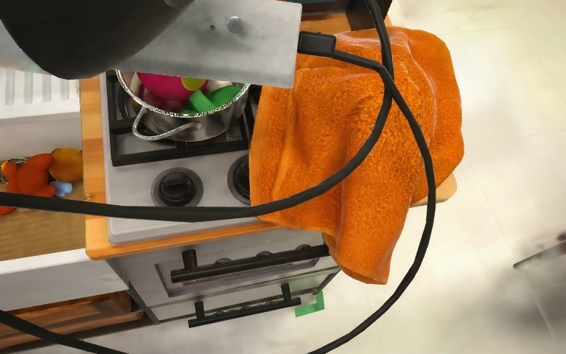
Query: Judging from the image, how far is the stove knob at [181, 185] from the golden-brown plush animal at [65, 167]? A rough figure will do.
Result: The straight-line distance between the stove knob at [181, 185] and the golden-brown plush animal at [65, 167] is 0.18 meters.
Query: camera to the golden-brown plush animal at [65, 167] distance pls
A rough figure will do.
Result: Along the camera's viewing axis, the golden-brown plush animal at [65, 167] is 0.52 meters out.
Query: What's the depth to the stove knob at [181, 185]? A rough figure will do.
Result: The stove knob at [181, 185] sits 0.42 meters from the camera.
